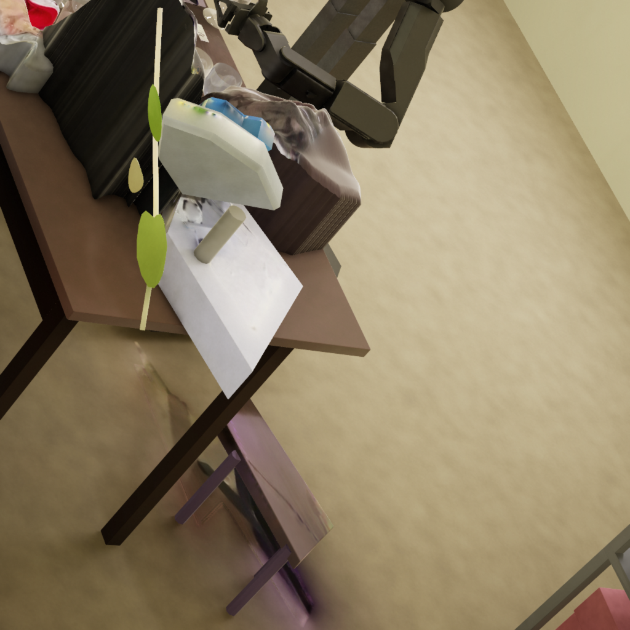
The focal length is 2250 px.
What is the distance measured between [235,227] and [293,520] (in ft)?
3.07

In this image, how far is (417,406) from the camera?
611.0 cm

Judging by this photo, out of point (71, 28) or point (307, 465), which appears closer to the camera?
point (71, 28)

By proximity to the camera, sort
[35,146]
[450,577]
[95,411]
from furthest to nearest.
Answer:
[450,577]
[95,411]
[35,146]

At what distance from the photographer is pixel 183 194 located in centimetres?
449.0

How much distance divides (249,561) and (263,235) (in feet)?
3.29

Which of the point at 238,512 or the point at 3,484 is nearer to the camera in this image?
the point at 3,484

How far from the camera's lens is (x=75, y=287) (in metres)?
4.29

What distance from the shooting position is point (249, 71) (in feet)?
22.20

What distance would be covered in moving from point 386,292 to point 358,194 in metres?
1.61

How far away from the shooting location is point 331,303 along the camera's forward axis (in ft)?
15.62

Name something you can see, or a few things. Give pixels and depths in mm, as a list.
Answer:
- grey plastic bag [29,74]: 4575 mm

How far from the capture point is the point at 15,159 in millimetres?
4450

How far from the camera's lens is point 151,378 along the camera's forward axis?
5526mm

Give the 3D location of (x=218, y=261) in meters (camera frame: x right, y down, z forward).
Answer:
(-0.192, -0.105, 4.457)

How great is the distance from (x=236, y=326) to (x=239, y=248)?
0.24 metres

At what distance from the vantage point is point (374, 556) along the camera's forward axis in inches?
219.37

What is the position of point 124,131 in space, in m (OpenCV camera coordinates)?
(-0.378, -0.363, 4.466)
